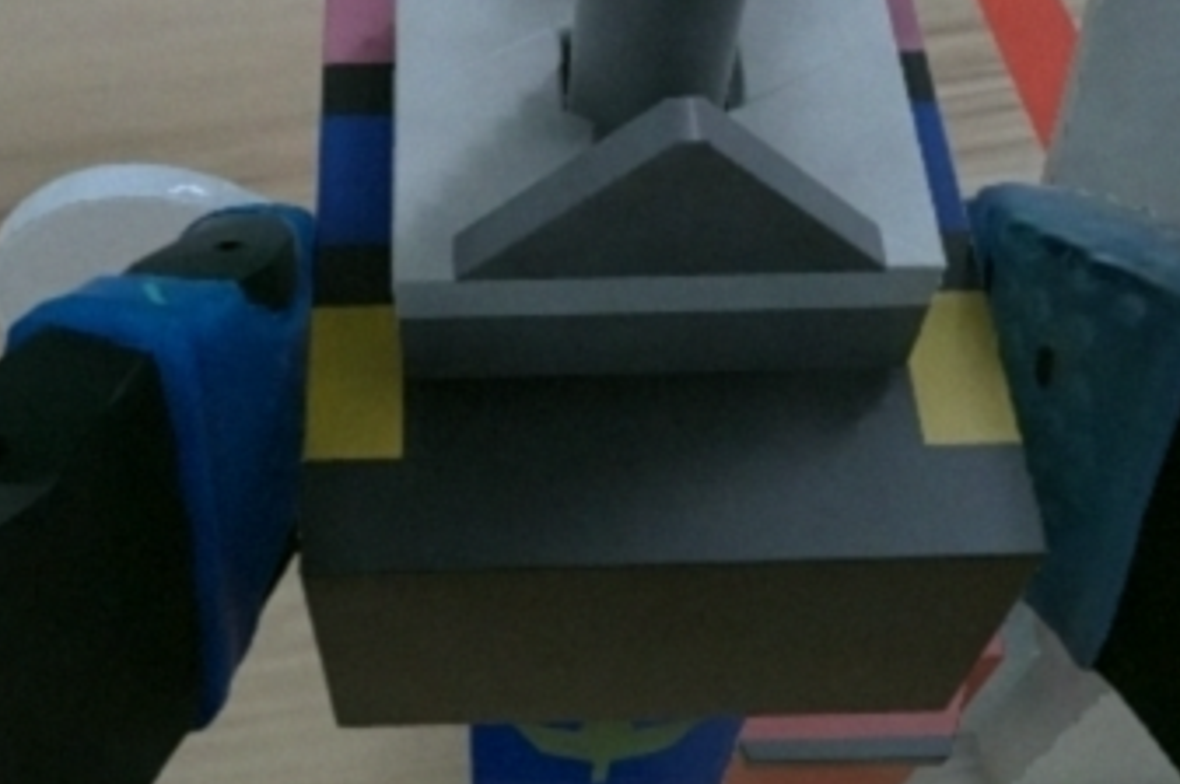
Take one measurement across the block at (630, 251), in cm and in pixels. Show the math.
Actual size: about 4.4 cm
Endpoints: (311, 260), (973, 242)
Size in the image = sqrt((973 - 311)^2 + (260 - 242)^2) = 662 px
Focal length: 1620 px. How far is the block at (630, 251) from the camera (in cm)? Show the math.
Distance from the camera = focal length * actual size / size in the image = 1620 * 4.4 / 662 = 10.8 cm
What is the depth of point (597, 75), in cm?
9.7
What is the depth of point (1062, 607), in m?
0.107
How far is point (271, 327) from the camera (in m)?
0.099
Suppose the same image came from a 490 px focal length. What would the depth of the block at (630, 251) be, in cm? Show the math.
Distance from the camera = focal length * actual size / size in the image = 490 * 4.4 / 662 = 3.3 cm
